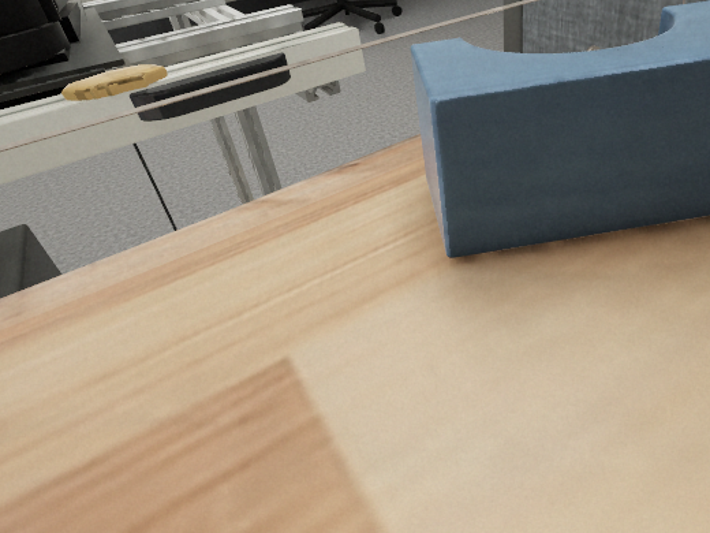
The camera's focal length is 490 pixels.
1. Okay, the point at 30,306 versus the point at 682,178: which one's closer to the camera?
the point at 682,178
2. Depth estimate for the point at 322,187, please.
115 mm
3. how far is it the point at 508,53 to the point at 322,187
53 mm
4. From the point at 153,483, how far is the point at 30,306?
52 mm
5. need distance the point at 395,287 to the point at 175,462
39 mm
6. Would the point at 153,483 be more than 40 mm from the camera in this shot? Yes or no?
yes
